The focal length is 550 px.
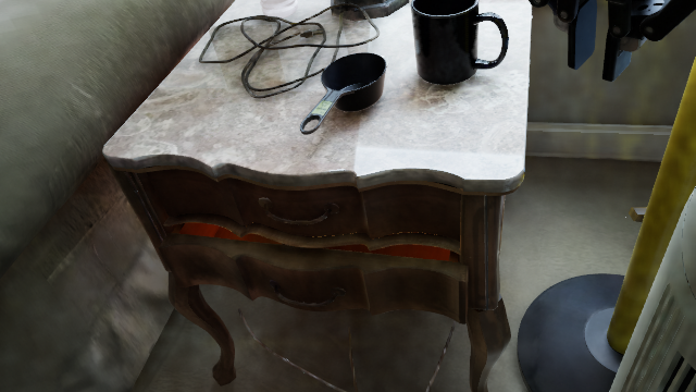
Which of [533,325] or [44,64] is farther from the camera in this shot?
[533,325]

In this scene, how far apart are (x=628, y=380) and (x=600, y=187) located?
0.982m

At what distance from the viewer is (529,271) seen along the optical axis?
1.161m

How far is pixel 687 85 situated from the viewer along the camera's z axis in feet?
1.987

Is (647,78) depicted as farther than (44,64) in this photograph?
Yes

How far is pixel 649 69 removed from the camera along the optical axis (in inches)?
47.28

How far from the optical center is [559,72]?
1.260m

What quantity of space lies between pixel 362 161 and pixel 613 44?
13.21 inches

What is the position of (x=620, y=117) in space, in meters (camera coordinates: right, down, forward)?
(0.640, -0.185, 1.297)

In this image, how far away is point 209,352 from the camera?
44.46 inches

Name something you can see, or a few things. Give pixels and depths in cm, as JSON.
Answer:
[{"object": "black mug", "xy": [442, 29], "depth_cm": 66.4}, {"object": "black measuring cup", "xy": [358, 85], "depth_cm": 74.6}, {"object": "dark brown cable", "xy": [275, 34], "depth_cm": 85.9}]

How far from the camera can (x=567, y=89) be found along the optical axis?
1285 millimetres

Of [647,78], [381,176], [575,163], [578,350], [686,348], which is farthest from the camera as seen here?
[575,163]

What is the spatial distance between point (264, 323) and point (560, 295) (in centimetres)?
59.6

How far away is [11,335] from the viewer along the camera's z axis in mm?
787

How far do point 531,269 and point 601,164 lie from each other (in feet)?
1.282

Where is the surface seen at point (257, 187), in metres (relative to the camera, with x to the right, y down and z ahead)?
(-0.115, -0.010, 0.699)

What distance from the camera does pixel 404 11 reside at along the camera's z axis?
897mm
